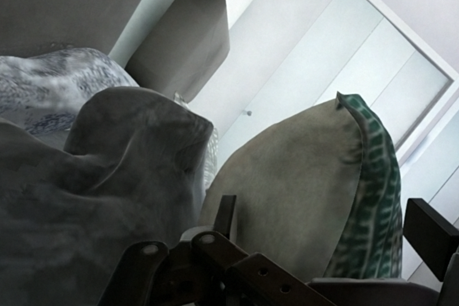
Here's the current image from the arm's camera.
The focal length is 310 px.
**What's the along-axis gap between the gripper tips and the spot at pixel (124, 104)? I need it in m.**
Around 0.12 meters forward.

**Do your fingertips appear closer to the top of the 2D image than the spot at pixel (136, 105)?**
No.

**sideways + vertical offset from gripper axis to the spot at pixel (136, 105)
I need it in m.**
Shift 0.14 meters to the left and 0.03 meters up.

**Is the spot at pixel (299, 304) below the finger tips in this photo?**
Yes.

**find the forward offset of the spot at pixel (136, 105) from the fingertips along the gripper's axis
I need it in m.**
Still 0.13 meters.

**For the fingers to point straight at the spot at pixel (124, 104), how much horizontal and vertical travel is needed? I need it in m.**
Correction is 0.15 meters to the left and 0.03 meters up.

